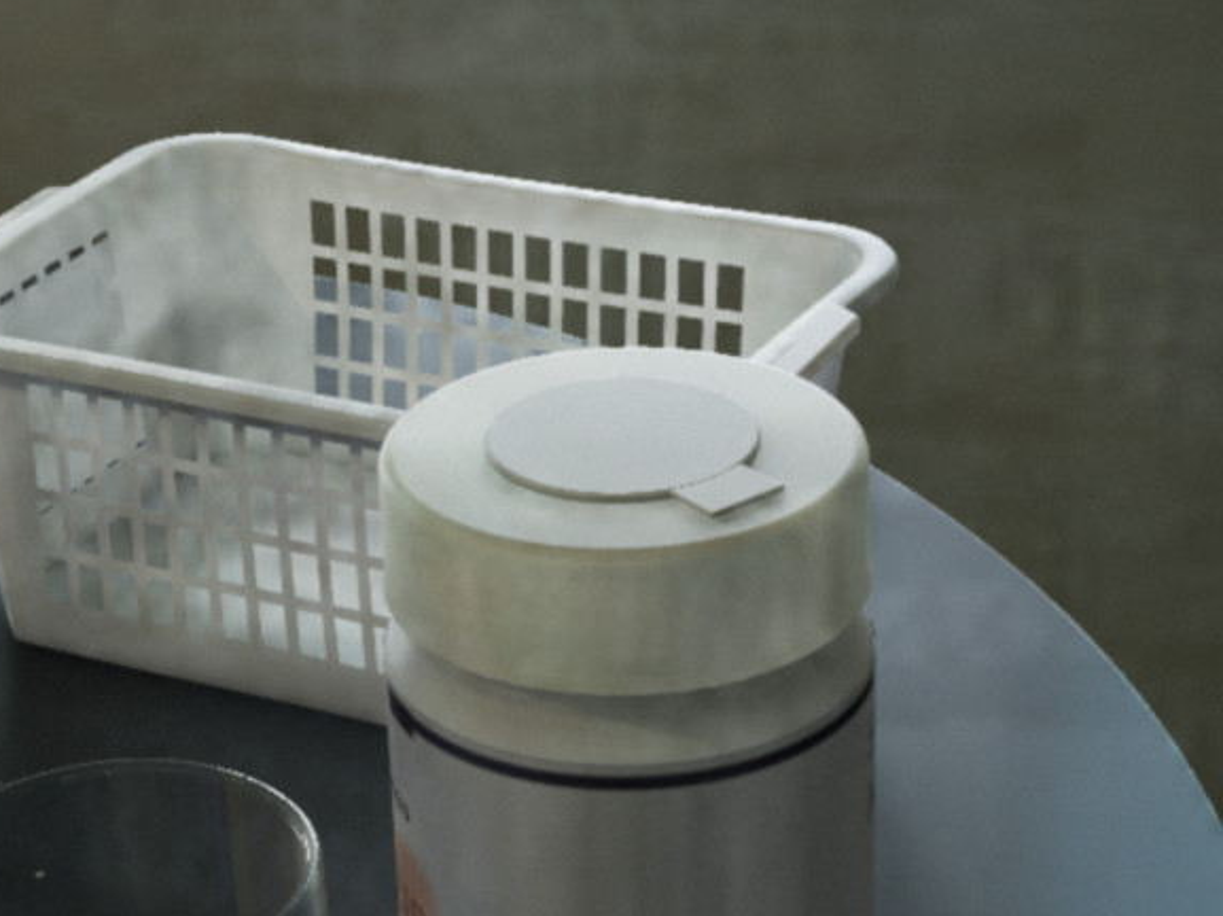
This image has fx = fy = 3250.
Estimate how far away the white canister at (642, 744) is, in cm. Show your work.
Real size ≈ 10.6 cm
Edges: (390, 752), (875, 737)
Size in pixels = √((875 - 390)² + (752 - 737)²) = 485 px
Depth = focal length × real size / size in pixels = 3250 × 10.6 / 485 = 71.0 cm
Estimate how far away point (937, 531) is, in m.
1.11
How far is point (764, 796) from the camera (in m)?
0.68
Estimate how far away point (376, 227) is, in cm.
114.6
